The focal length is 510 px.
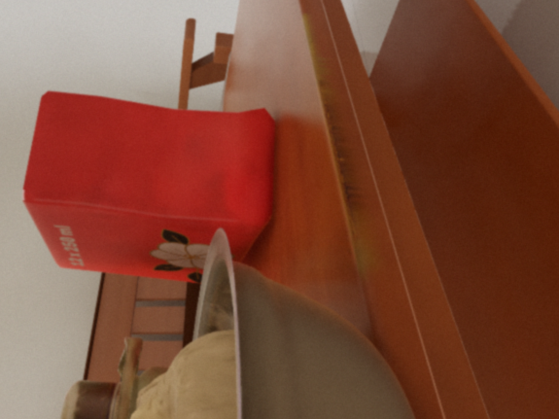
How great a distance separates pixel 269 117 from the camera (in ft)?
1.850

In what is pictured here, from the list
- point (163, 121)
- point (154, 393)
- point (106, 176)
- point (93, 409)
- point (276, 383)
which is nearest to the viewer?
point (276, 383)

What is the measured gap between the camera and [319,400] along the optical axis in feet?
0.551

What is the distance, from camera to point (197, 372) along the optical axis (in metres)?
0.248

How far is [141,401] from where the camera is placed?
11.48 inches

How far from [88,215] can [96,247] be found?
97 mm

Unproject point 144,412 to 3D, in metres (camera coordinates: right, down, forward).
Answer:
(-0.073, 0.110, 0.273)

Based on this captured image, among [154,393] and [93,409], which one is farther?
[93,409]

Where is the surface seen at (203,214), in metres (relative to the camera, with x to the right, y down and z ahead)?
(-0.077, 0.005, 0.512)

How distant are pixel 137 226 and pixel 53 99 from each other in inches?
6.35

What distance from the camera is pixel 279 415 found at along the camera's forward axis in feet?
0.504

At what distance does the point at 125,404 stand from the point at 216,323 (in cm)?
15.7

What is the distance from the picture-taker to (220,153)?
21.03 inches

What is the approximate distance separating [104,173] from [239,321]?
1.244ft

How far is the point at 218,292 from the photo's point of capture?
11.97 inches

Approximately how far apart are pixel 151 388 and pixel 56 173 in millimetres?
289

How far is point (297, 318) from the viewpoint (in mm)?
199

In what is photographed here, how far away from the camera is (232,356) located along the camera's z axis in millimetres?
253

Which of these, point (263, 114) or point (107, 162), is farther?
point (263, 114)

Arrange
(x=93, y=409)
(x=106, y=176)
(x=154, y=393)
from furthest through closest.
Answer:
(x=106, y=176) → (x=93, y=409) → (x=154, y=393)

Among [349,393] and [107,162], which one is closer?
[349,393]

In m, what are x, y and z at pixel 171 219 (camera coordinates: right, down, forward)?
(-0.111, 0.010, 0.513)
